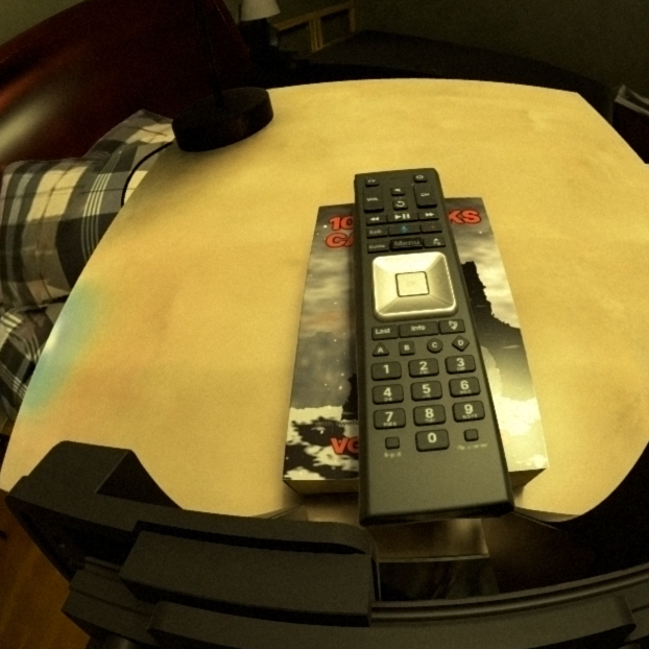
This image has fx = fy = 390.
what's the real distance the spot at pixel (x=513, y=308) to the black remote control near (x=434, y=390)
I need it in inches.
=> 3.0
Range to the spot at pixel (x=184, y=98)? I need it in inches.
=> 53.5
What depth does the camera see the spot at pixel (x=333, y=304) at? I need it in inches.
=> 7.7
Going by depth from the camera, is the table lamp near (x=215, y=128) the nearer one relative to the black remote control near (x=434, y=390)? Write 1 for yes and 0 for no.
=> 0
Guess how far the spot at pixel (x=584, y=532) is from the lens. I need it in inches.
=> 2.4
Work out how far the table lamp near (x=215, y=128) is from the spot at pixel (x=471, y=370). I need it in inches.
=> 14.5
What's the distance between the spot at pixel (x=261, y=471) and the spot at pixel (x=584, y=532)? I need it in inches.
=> 5.8
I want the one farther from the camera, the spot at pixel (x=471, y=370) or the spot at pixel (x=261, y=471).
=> spot at pixel (x=261, y=471)
